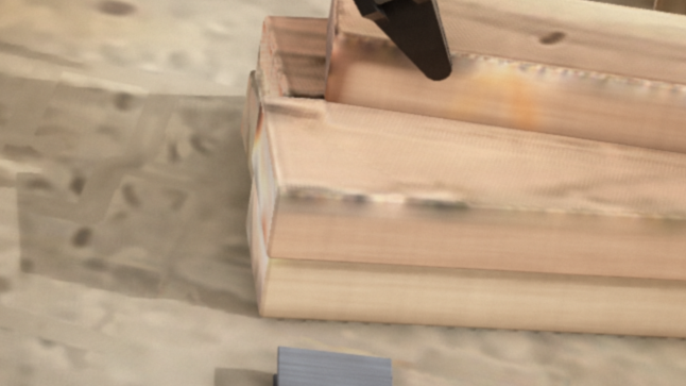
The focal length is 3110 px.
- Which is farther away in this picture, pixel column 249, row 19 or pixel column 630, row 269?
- That would be pixel column 249, row 19.
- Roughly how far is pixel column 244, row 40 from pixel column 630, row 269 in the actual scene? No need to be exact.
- About 0.19 metres apart.
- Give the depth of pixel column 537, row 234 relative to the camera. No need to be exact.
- Estimated at 0.90 metres.
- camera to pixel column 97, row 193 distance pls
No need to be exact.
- 0.95 metres or so.
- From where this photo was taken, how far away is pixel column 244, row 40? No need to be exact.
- Estimated at 1.04 metres.
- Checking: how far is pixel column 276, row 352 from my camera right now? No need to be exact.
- Maybe 0.89 metres.
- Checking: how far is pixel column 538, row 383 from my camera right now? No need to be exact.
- I'd say 0.90 metres.
